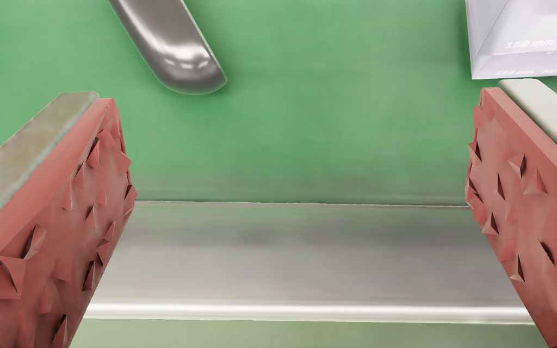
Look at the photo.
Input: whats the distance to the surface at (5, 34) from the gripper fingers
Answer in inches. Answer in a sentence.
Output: The surface at (5, 34) lies roughly 7.5 inches from the fingertips.
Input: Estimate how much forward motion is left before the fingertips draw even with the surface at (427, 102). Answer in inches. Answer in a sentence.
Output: Looking down the gripper's axis, the fingertips are behind the surface at (427, 102) by 5.4 inches.
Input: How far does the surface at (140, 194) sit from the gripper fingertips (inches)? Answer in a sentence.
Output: The separation between the fingertips and the surface at (140, 194) measures 5.6 inches.
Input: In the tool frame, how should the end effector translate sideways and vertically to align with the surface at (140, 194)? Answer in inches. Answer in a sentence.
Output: The in-plane displacement from the gripper axis to the surface at (140, 194) amounts to 2.2 inches to the left and 2.9 inches down.
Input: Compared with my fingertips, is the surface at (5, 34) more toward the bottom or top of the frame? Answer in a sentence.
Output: The surface at (5, 34) is closer to the top edge than the fingertips.
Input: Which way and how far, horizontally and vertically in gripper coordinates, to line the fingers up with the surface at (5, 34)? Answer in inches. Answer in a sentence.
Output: The alignment correction needed for the surface at (5, 34) in the gripper's frame is 4.5 inches to the left and 0.9 inches down.
